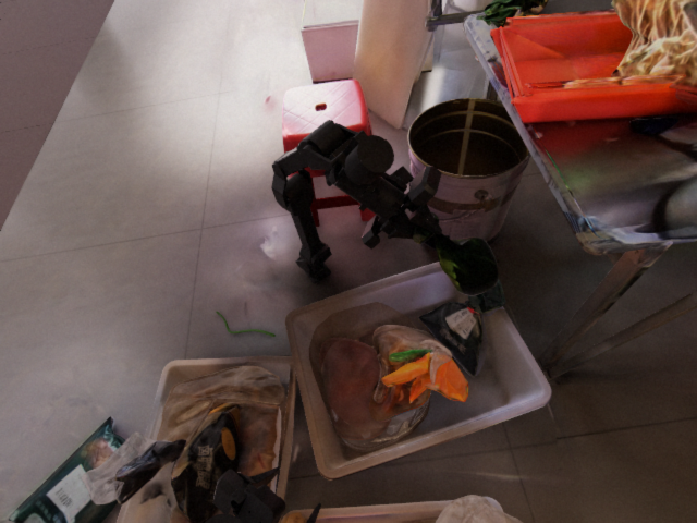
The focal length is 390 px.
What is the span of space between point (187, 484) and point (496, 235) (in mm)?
1002

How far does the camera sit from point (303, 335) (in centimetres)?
99.0

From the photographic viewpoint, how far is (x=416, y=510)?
28.86 inches

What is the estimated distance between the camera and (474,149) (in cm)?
117.5

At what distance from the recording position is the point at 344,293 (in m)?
0.972

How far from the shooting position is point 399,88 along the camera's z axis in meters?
1.455

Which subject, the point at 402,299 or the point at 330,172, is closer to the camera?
the point at 330,172

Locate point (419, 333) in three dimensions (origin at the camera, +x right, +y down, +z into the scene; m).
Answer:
(0.168, 0.171, 0.918)

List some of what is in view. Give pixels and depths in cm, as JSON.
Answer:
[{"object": "orange tray", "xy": [563, 52], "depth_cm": 74.2}]

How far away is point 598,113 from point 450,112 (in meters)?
0.490

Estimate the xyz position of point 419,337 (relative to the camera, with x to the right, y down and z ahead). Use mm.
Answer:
(164, 174, 894)

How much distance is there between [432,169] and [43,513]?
1112mm

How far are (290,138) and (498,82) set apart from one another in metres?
0.539

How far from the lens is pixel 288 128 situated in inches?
41.83

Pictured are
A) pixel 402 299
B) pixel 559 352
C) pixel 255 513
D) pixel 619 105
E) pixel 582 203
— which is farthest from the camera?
pixel 402 299

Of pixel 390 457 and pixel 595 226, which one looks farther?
pixel 390 457

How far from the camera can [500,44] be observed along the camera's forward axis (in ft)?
2.438

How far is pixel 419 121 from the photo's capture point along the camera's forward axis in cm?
104.4
